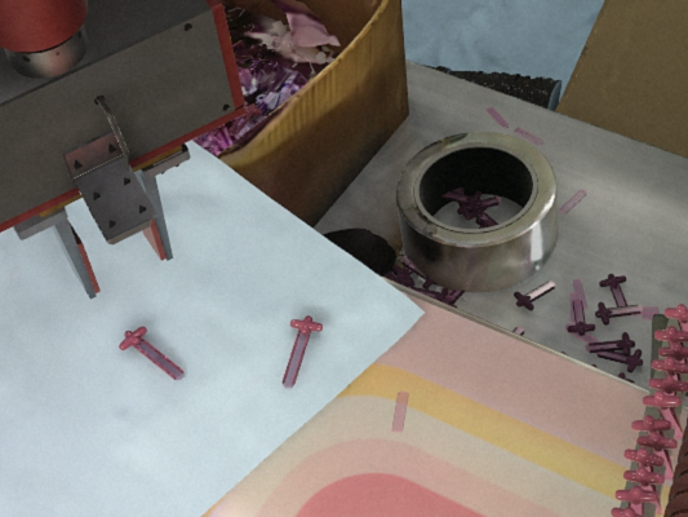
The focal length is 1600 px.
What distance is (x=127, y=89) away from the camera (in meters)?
0.744

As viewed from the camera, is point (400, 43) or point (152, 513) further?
point (400, 43)

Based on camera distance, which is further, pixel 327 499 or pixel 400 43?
pixel 400 43

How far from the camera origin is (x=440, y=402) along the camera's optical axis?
82.0cm

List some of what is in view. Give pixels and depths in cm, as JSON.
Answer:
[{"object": "tape roll", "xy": [474, 158], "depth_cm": 109.1}]

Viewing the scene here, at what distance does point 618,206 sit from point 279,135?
0.248 meters

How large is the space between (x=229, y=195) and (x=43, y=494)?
218 millimetres

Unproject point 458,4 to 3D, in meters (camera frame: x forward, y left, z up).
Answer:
(1.513, -0.109, 0.241)

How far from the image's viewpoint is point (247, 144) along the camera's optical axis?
38.80 inches

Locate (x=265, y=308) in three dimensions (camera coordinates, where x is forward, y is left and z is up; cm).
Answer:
(87.3, 4.3, -2.7)

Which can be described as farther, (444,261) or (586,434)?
(444,261)

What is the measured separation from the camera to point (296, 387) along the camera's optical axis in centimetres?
83.6

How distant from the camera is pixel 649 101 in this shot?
4.431ft

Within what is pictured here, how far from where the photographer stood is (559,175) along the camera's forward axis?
1.121 metres

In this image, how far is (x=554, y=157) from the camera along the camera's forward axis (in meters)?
1.134

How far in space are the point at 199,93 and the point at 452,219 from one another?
37.0 centimetres

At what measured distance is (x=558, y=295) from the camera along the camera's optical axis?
1.049 meters

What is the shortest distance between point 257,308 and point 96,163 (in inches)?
5.90
